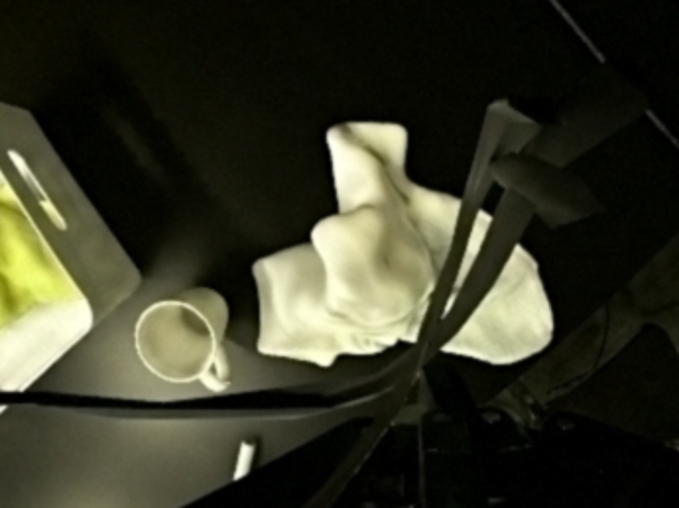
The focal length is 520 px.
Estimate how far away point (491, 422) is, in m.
0.120
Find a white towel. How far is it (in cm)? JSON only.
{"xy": [398, 245], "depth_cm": 48.9}
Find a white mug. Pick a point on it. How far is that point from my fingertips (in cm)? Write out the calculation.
Where the fingertips would meet: pixel (434, 390), depth ≈ 16.9 cm
White mug: pixel (178, 345), depth ≈ 54.2 cm
Ahead = object depth - fingertip depth = 54.2 - 16.9 = 37.3 cm
Right of the fingertips ≈ -20.0 cm
Down from the fingertips ≈ 1.5 cm
Straight-line distance = √(ahead² + right² + down²) = √(37.3² + (-20.0)² + 1.5²) = 42.4 cm
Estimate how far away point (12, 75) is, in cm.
51.1
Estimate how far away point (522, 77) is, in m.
0.502
